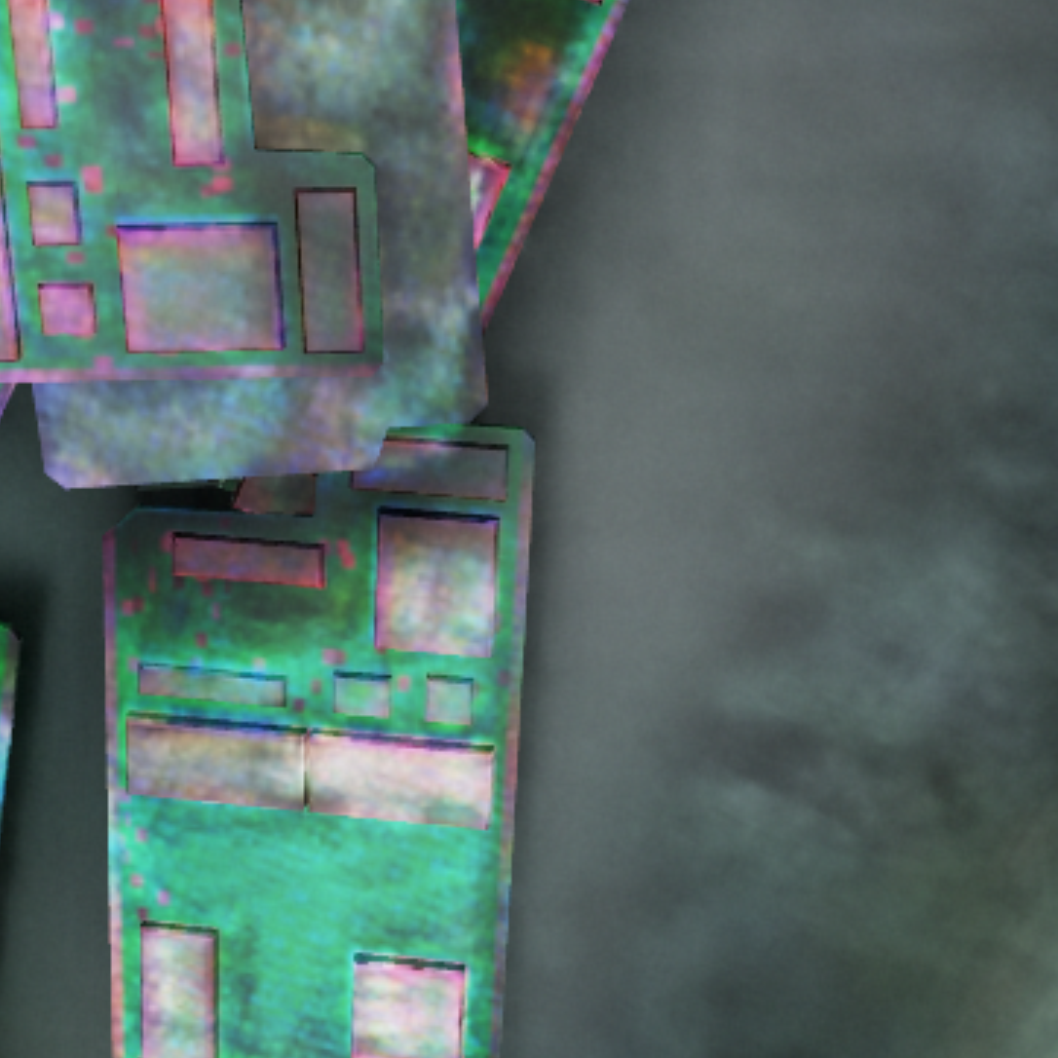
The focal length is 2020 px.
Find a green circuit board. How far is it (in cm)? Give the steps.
Pixel: (296, 971)
Edges: (108, 835), (510, 858)
Size in pixels = sqrt((510 - 108)**2 + (858 - 835)**2) = 403 px
True size ~ 3.9 cm
Depth = focal length * true size / size in pixels = 2020 * 3.9 / 403 = 19.5 cm
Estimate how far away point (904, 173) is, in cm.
17.4
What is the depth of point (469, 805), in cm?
18.8
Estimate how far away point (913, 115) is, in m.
0.172
